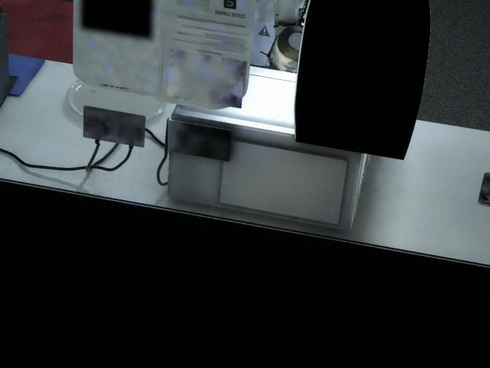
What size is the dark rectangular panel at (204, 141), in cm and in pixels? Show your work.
Actual size ~ 14.5 cm
Edge pixels: (167, 135), (230, 146)
Size in pixels = sqrt((230 - 167)**2 + (146 - 135)**2) = 64 px
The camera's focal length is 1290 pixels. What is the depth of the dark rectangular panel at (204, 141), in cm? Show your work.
Distance = focal length * actual size / size in pixels = 1290 * 14.5 / 64 = 292.3 cm
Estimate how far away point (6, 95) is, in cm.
338.8
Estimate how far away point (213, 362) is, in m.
3.249
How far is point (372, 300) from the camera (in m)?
3.036
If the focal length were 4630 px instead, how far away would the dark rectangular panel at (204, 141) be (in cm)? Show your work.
Distance = focal length * actual size / size in pixels = 4630 * 14.5 / 64 = 1049.0 cm
